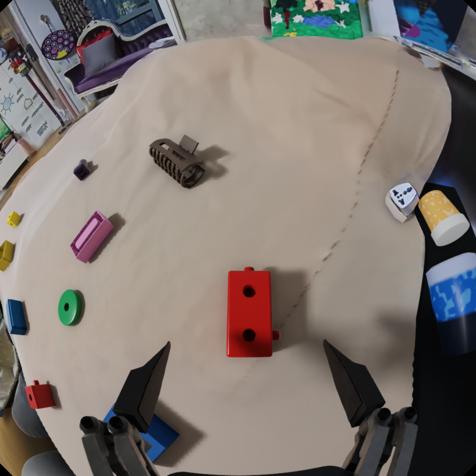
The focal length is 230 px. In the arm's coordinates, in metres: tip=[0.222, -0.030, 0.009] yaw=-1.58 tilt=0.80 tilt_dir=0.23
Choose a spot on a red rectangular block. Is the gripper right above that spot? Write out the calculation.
Red rectangular block: at (254, 299)
Where the gripper would land: (254, 340)
Gap right in the image ≈ 0.001 m
Gap up in the image ≈ 0.033 m
Image right, in the arm's axes = (cos(yaw), sin(yaw)) = (cos(-1.58), sin(-1.58)) = (-0.009, -1.000)
Image up, in the arm's axes = (-sin(yaw), cos(yaw)) = (1.000, -0.009)
Move = gap right * image right + gap up * image up = 0.001 * (-0.009, -1.000) + 0.033 * (1.000, -0.009) = (0.033, -0.001) m
Target = tip + move = (0.222, -0.030) + (0.033, -0.001) = (0.255, -0.031) m
Distance to move = sqrt(0.033^2 + (-0.001)^2) = 0.033 m
Lined up (within 0.02 m)? 0.033 >= 0.02, so no
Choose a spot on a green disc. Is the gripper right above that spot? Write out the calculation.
Green disc: at (71, 308)
Where the gripper would land: (254, 340)
Gap right in the image ≈ -0.230 m
Gap up in the image ≈ 0.020 m
Image right, in the arm's axes = (cos(yaw), sin(yaw)) = (cos(-1.58), sin(-1.58)) = (-0.009, -1.000)
Image up, in the arm's axes = (-sin(yaw), cos(yaw)) = (1.000, -0.009)
Move = gap right * image right + gap up * image up = -0.230 * (-0.009, -1.000) + 0.020 * (1.000, -0.009) = (0.022, 0.230) m
Target = tip + move = (0.222, -0.030) + (0.022, 0.230) = (0.244, 0.200) m
Distance to move = sqrt(0.022^2 + 0.230^2) = 0.231 m
Lined up (within 0.02 m)? 0.231 >= 0.02, so no
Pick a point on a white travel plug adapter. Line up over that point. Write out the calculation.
White travel plug adapter: at (395, 197)
Where the gripper would land: (254, 340)
Gap right in the image ≈ 0.184 m
Gap up in the image ≈ 0.153 m
Image right, in the arm's axes = (cos(yaw), sin(yaw)) = (cos(-1.58), sin(-1.58)) = (-0.009, -1.000)
Image up, in the arm's axes = (-sin(yaw), cos(yaw)) = (1.000, -0.009)
Move = gap right * image right + gap up * image up = 0.184 * (-0.009, -1.000) + 0.153 * (1.000, -0.009) = (0.151, -0.185) m
Target = tip + move = (0.222, -0.030) + (0.151, -0.185) = (0.373, -0.215) m
Distance to move = sqrt(0.151^2 + (-0.185)^2) = 0.239 m
Already lined up (within 0.02 m)? 0.239 >= 0.02, so no
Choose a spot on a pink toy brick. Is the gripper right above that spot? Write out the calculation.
Pink toy brick: at (92, 235)
Where the gripper would land: (254, 340)
Gap right in the image ≈ -0.197 m
Gap up in the image ≈ 0.110 m
Image right, in the arm's axes = (cos(yaw), sin(yaw)) = (cos(-1.58), sin(-1.58)) = (-0.009, -1.000)
Image up, in the arm's axes = (-sin(yaw), cos(yaw)) = (1.000, -0.009)
Move = gap right * image right + gap up * image up = -0.197 * (-0.009, -1.000) + 0.110 * (1.000, -0.009) = (0.112, 0.196) m
Target = tip + move = (0.222, -0.030) + (0.112, 0.196) = (0.334, 0.166) m
Distance to move = sqrt(0.112^2 + 0.196^2) = 0.226 m
Lined up (within 0.02 m)? 0.226 >= 0.02, so no
